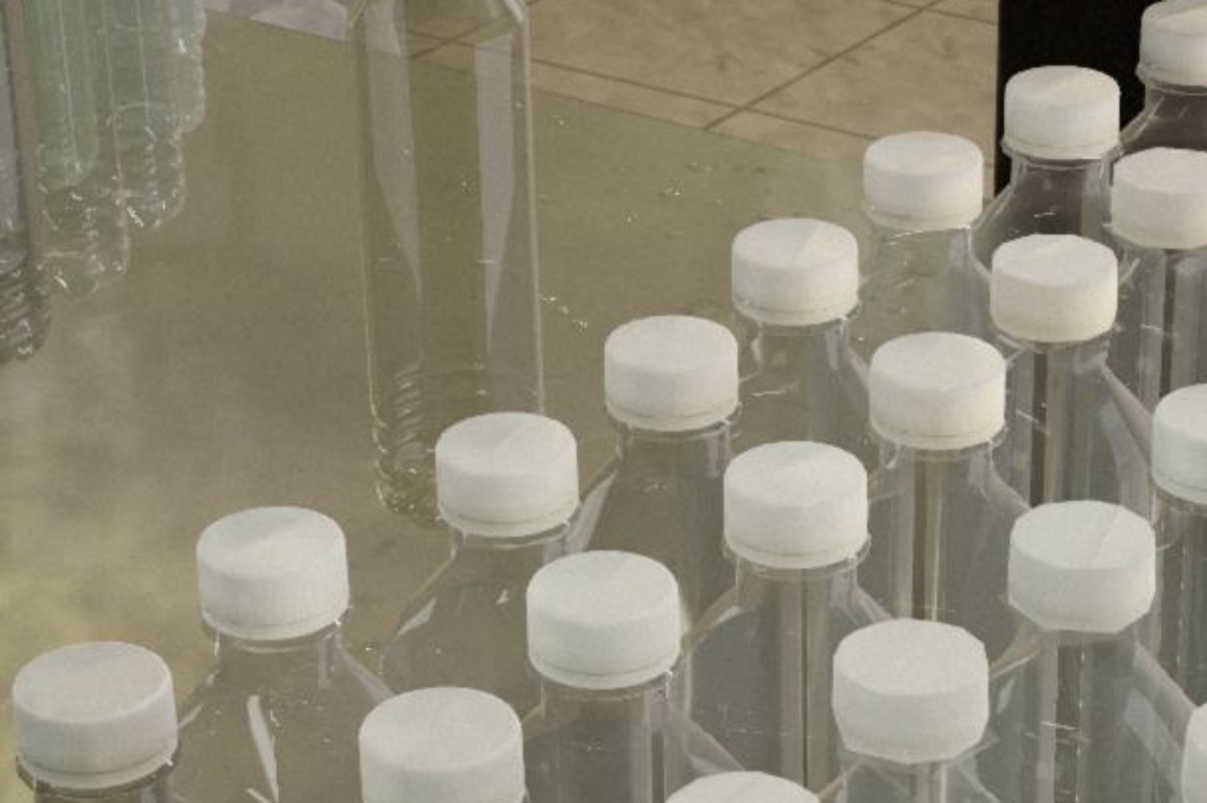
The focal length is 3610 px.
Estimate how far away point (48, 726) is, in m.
0.66
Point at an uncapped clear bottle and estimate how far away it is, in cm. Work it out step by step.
Location: (472, 38)
Edge pixels: (360, 232), (534, 223)
Apparent size = sqrt((534 - 360)^2 + (232 - 223)^2) = 174 px
Actual size ≈ 5.5 cm
Depth = focal length * actual size / apparent size = 3610 * 5.5 / 174 = 114.1 cm
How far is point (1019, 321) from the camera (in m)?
0.83
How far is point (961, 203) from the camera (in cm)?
88.5
